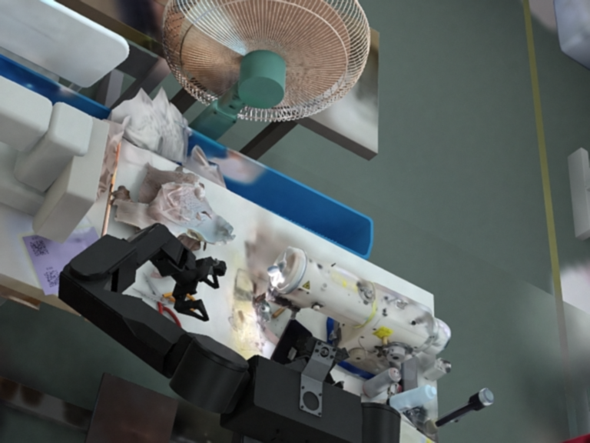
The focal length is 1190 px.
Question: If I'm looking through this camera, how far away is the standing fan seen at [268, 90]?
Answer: 313 cm.

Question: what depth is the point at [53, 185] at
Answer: 270 cm.

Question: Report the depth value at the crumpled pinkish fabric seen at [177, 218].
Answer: 295 cm.

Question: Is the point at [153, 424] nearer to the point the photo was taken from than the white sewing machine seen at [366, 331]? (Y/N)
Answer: N.

